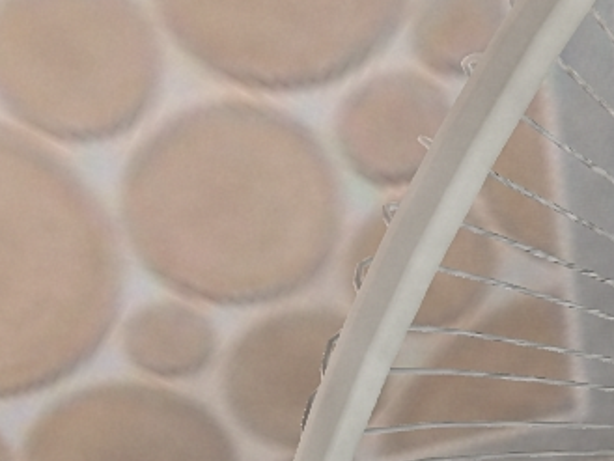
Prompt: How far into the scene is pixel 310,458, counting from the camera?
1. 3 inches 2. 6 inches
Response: 1. 3 inches

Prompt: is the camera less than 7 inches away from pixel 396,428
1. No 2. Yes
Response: 2. Yes

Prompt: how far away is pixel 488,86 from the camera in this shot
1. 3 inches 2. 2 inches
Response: 1. 3 inches

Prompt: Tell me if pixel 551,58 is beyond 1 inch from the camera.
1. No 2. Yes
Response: 2. Yes

